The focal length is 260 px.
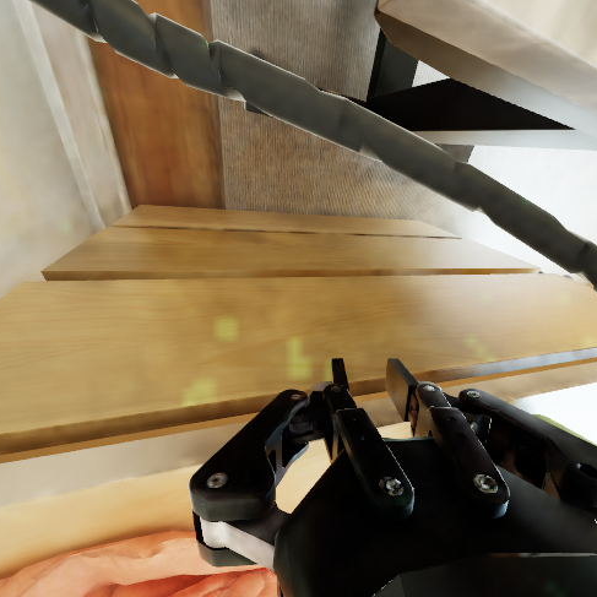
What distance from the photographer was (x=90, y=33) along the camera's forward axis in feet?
0.27

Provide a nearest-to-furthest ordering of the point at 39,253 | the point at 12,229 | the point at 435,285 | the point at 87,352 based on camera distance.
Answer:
1. the point at 87,352
2. the point at 435,285
3. the point at 12,229
4. the point at 39,253

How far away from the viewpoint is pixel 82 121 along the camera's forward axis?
0.60m

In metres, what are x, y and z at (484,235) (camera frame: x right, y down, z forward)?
(0.758, -0.227, 1.013)

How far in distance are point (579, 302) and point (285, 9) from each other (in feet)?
2.67

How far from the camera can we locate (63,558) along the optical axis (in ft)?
0.44

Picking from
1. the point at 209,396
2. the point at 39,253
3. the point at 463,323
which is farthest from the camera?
the point at 39,253

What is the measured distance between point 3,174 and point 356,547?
0.55 m

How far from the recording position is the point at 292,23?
2.214 ft

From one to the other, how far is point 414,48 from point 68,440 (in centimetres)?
29.7

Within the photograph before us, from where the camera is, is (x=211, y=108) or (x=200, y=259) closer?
(x=200, y=259)

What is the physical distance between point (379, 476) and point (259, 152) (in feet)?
2.69

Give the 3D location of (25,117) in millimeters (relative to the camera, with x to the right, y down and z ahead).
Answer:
(-380, -244, 464)

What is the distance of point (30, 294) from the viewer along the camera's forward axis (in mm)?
285

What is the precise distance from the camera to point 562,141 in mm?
293

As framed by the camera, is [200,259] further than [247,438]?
Yes

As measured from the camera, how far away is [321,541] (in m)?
0.05

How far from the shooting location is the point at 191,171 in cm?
75.9

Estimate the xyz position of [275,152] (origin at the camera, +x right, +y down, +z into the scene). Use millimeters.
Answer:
(-47, -364, 770)

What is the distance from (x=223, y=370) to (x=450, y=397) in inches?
6.04

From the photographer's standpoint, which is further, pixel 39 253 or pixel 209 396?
pixel 39 253

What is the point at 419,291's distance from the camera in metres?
0.35

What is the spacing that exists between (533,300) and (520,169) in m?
0.86
